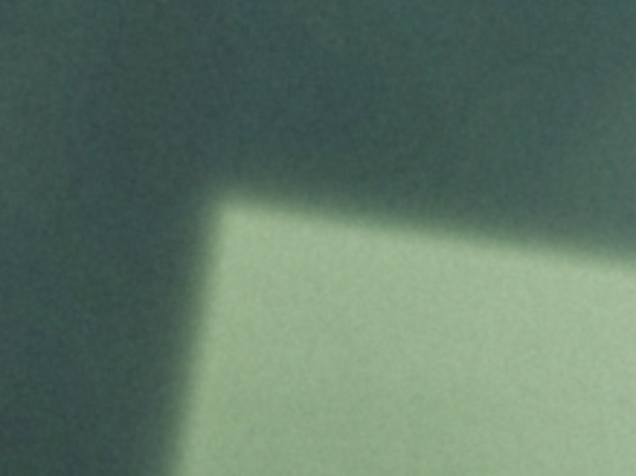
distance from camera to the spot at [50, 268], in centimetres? 11.4 centimetres.
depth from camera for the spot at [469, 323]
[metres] 0.113 metres.
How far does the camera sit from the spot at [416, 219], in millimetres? 114 millimetres.
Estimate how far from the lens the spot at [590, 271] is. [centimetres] 11.3 centimetres.
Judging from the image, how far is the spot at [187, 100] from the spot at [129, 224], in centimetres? 1.0 centimetres.
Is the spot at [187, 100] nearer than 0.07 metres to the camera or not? Nope.
